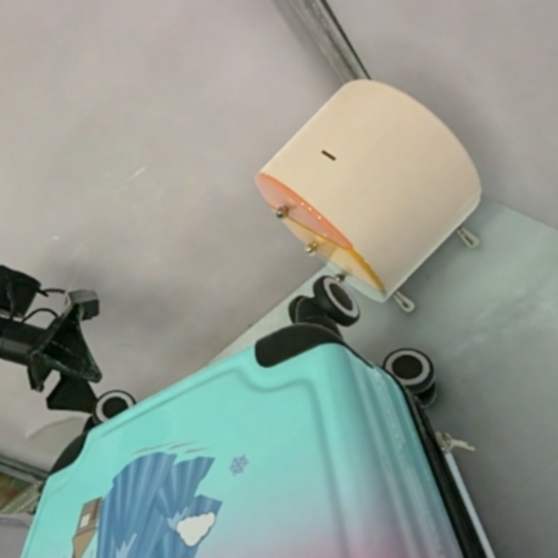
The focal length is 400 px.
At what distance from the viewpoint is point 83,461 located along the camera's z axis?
1.327 feet

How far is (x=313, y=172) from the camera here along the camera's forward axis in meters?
0.454

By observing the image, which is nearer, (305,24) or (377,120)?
(377,120)

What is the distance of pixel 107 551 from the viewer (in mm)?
303

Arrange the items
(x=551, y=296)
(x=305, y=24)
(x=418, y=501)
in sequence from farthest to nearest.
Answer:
(x=305, y=24) > (x=551, y=296) > (x=418, y=501)

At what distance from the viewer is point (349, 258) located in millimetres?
475

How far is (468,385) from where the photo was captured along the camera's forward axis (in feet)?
1.553

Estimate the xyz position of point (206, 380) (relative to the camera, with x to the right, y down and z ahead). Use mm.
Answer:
(-67, 93, 359)

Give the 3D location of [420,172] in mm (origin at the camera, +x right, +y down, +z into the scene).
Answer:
(152, -116, 450)

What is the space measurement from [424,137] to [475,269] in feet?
0.677

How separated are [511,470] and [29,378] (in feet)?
1.816

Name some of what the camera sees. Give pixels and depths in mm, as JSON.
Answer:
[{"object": "white small cabinet", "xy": [369, 188], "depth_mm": 444}]

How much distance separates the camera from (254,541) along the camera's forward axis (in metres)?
0.241

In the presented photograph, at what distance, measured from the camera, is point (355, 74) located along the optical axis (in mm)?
619

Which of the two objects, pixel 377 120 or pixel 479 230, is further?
pixel 479 230

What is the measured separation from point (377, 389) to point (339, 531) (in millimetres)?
112

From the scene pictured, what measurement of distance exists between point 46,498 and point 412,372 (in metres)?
0.422

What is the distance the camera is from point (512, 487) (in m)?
0.396
